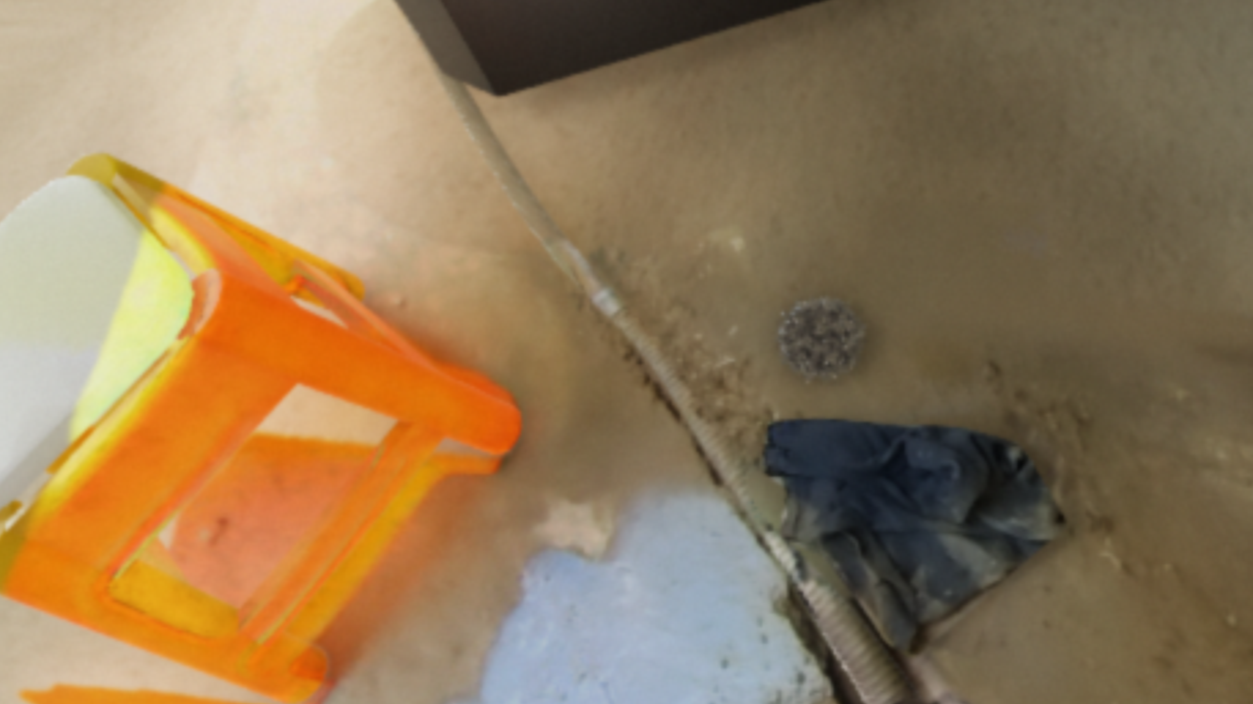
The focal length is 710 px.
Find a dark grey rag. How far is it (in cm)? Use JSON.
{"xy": [900, 513], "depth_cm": 52.4}
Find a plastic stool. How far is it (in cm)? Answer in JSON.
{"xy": [42, 280], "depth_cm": 41.5}
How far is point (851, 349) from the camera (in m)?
0.591
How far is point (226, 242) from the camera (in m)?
0.497
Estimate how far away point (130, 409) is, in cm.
38.4
